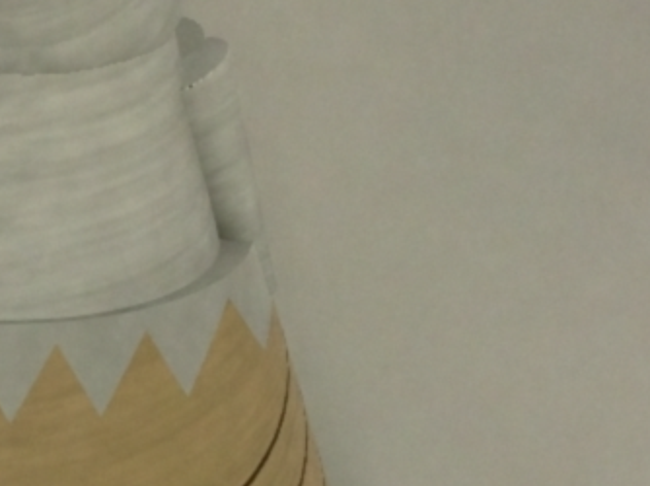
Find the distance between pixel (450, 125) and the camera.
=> Around 633 mm.
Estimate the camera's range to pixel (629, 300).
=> The depth is 603 mm.
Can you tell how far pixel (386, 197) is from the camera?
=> It's 617 mm away.
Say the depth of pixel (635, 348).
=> Maybe 594 mm.
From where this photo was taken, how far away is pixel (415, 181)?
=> Roughly 621 mm.
